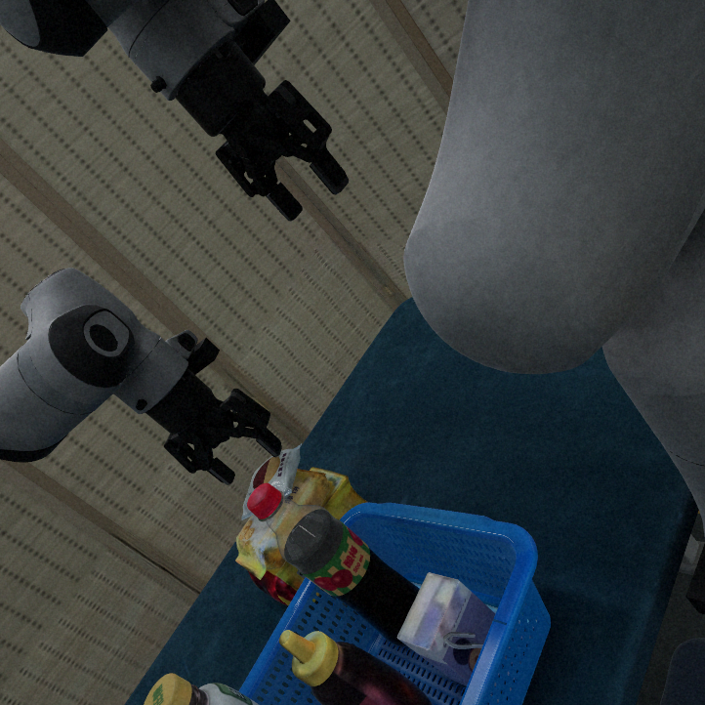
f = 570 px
<question>Assess if the surface at column 28, row 549 is at a larger distance from the camera than the dark drink bottle at column 340, row 549. Answer yes or no.</question>
<answer>Yes.</answer>
<question>Assess if the surface at column 231, row 330 is at a larger distance from the camera than the dark honey bottle at column 385, row 694. Answer yes or no.</question>
<answer>Yes.</answer>
<question>Assess if the surface at column 87, row 436 is at a larger distance from the camera than the surface at column 466, row 193. Answer yes or no.</question>
<answer>Yes.</answer>
<question>Assess if the surface at column 318, row 211 is at a larger distance from the camera than the surface at column 22, row 275. Answer yes or no.</question>
<answer>Yes.</answer>
<question>Quick one: depth of the surface at column 381, row 148 in meters? Reply in plain English.</question>
<answer>Maybe 1.31 meters.</answer>
<question>What distance is there between the dark honey bottle at column 385, row 694 and the dark drink bottle at column 340, row 549 in meters? Reply in plain English.</question>
<answer>It comes to 0.13 meters.</answer>
